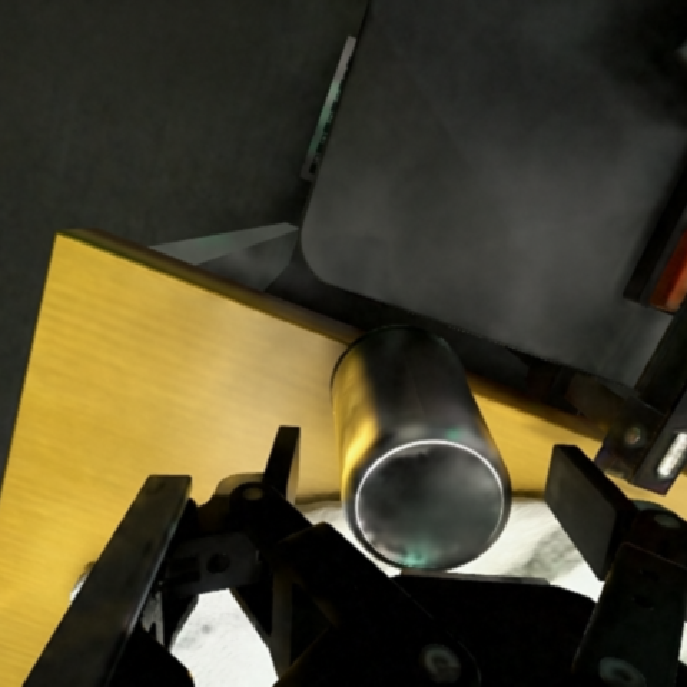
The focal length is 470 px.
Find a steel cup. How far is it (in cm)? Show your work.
Pixel: (411, 385)
Endpoints: (339, 481), (483, 419)
Span in pixels = √((483 - 339)² + (481 - 419)²) = 157 px
Real span ≈ 4.9 cm
Distance from the camera = focal length × real span / span in pixels = 470 × 4.9 / 157 = 14.7 cm
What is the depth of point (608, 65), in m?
0.184
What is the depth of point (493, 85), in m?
0.187
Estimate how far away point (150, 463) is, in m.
0.241
